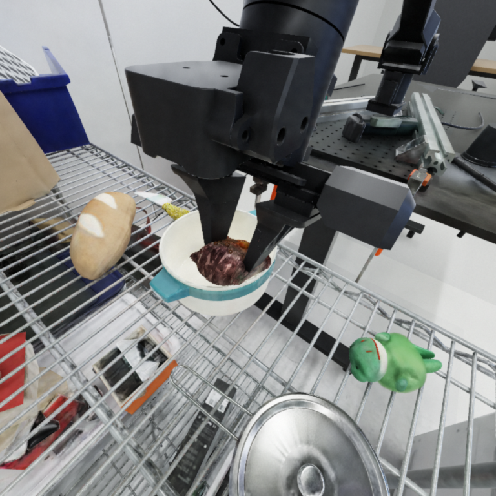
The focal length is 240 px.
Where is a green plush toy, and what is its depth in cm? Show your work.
Position in the image: (387, 359)
Opposite edges: (386, 388), (402, 334)
Size in the image = √((402 − 386)² + (388 − 334)²) = 56 px
Real size ≈ 5.1 cm
Distance from the camera = focal length × real size / size in the image = 240 × 5.1 / 56 = 21.9 cm
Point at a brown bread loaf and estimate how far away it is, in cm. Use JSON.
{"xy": [108, 237], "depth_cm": 27.6}
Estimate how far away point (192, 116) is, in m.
0.082
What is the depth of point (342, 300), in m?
1.156
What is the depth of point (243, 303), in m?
0.251
